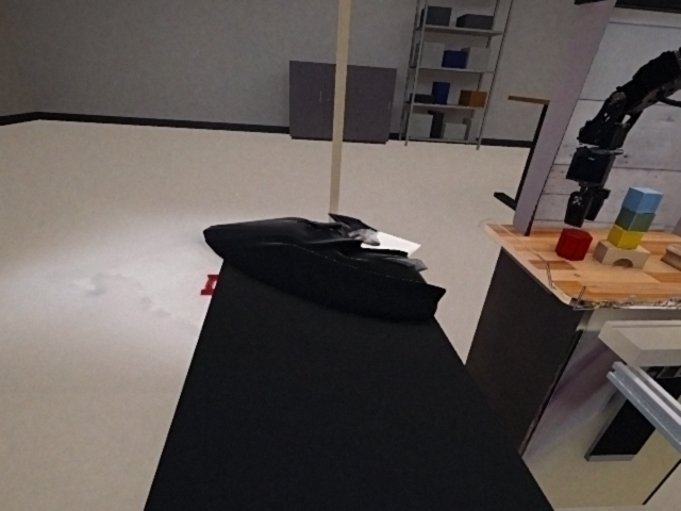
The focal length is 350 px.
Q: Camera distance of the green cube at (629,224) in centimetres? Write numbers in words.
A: fifty-one centimetres
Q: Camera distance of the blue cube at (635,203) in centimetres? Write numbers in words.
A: fifty centimetres
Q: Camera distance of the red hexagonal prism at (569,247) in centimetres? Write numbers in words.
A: fifty-four centimetres
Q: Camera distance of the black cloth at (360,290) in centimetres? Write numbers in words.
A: forty-three centimetres
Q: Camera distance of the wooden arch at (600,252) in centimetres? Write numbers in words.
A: fifty-five centimetres
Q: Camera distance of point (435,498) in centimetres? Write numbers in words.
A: twenty-four centimetres
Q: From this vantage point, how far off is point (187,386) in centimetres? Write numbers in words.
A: thirty-one centimetres
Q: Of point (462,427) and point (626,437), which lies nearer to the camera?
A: point (462,427)
